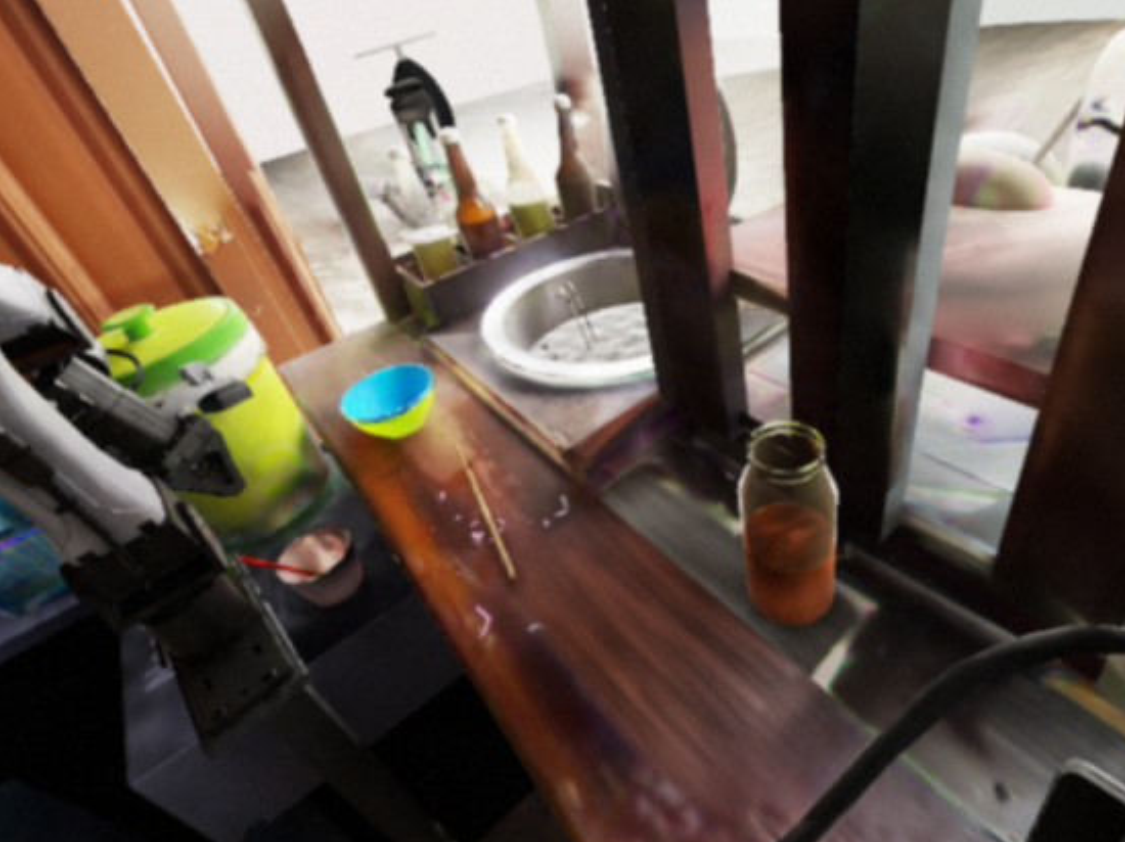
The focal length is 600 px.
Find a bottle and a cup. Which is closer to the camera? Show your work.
Bottle: pixel (528, 207), depth ≈ 106.6 cm
Cup: pixel (326, 550), depth ≈ 80.6 cm
Comparison: 80.6 < 106.6
Closer: cup
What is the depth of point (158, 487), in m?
0.49
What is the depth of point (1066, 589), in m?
0.40
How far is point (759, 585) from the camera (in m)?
0.48
